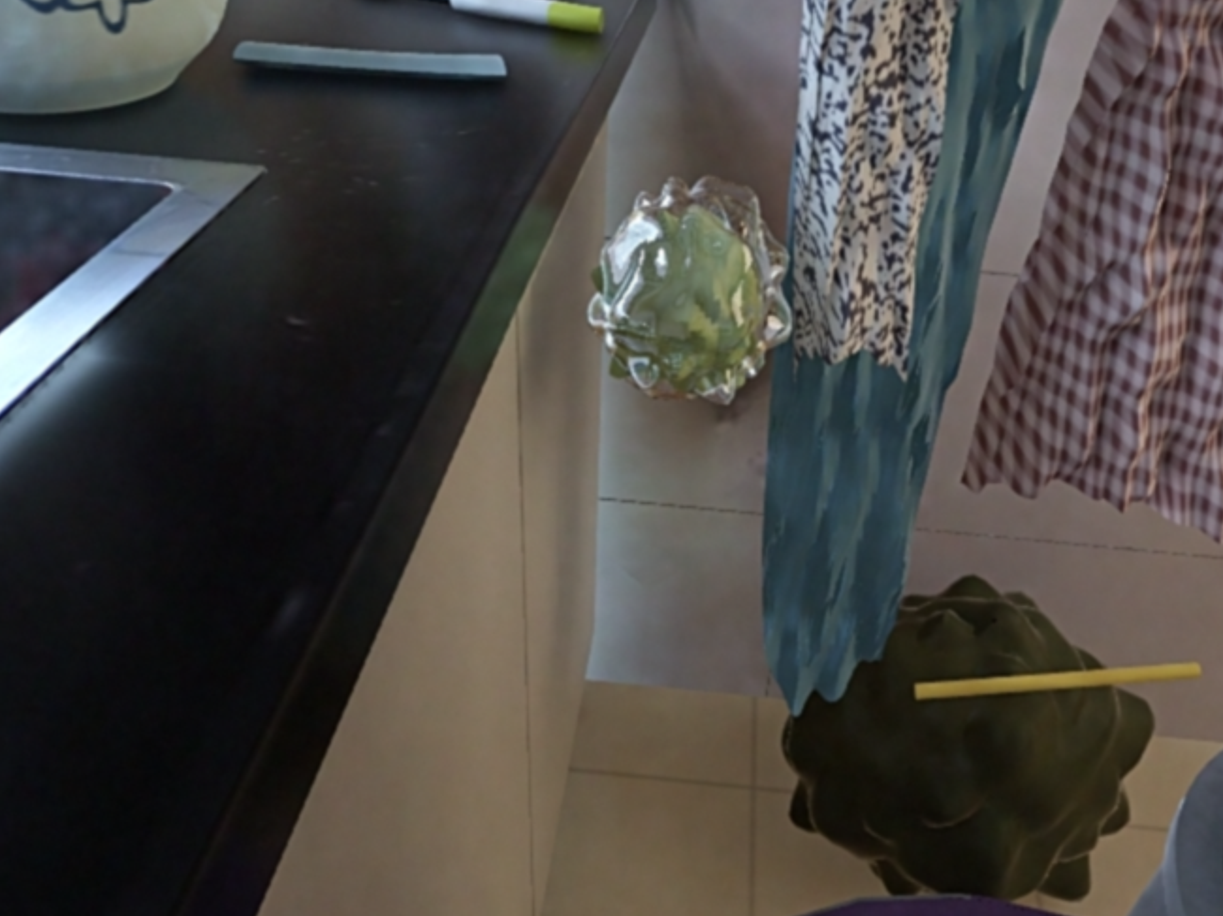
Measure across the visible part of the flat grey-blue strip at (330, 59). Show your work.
Real size ≈ 13.5 cm
Edge pixels: (233, 54), (506, 69)
Size in the image = √((506 − 233)² + (69 − 54)²) = 273 px
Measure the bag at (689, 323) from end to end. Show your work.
Real size ≈ 11.4 cm
Edge pixels: (689, 189), (689, 398)
Size in the image = 398 − 189 = 209 px
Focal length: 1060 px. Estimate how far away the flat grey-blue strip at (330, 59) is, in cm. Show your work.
Depth = focal length × real size / size in the image = 1060 × 13.5 / 273 = 52.4 cm
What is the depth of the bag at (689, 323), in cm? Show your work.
Depth = focal length × real size / size in the image = 1060 × 11.4 / 209 = 57.8 cm
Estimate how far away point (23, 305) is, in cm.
45.0
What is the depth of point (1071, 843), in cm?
98.6
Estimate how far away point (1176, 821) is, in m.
0.311
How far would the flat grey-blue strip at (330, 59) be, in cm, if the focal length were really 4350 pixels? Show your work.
Depth = focal length × real size / size in the image = 4350 × 13.5 / 273 = 215.1 cm
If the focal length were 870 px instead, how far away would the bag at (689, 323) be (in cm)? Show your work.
Depth = focal length × real size / size in the image = 870 × 11.4 / 209 = 47.5 cm
